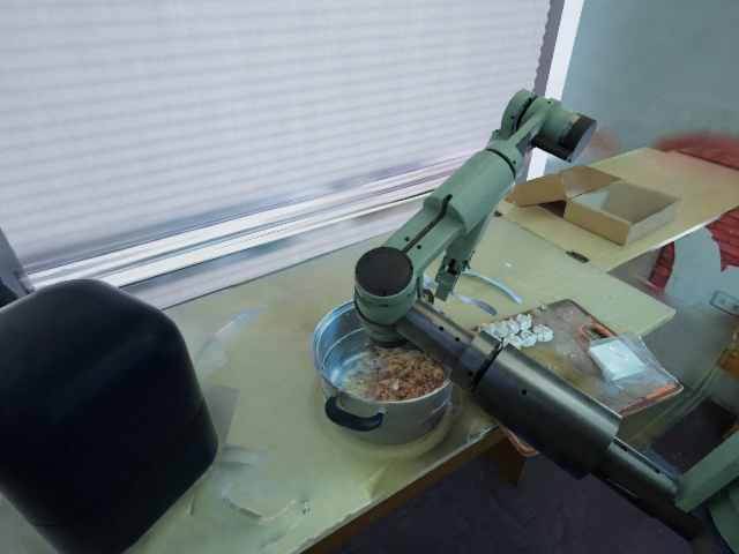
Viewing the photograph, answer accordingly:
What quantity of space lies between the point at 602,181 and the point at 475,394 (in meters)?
1.329

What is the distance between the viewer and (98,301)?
1.897 feet

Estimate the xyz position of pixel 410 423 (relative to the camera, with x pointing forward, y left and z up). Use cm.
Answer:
(70.7, -6.6, -23.6)

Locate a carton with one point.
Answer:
[558, 193]

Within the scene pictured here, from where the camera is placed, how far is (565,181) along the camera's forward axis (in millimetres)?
1487

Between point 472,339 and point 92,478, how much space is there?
0.472m

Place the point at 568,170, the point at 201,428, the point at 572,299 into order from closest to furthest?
the point at 201,428 < the point at 572,299 < the point at 568,170

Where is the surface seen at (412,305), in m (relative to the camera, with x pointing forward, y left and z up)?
(0.483, -0.048, -0.031)

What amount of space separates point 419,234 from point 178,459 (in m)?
0.480

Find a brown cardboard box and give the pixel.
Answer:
(594, 214)

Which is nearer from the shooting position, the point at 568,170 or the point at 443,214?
the point at 443,214

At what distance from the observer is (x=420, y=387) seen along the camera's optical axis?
2.615ft

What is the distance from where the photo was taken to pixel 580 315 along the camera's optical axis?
1005mm

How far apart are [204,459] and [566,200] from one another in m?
1.240

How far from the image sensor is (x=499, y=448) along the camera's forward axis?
1751mm

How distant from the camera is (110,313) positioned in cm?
55.8

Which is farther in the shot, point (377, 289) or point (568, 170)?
point (568, 170)

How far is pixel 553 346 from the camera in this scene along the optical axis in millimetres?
924

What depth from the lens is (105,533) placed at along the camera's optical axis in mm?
564
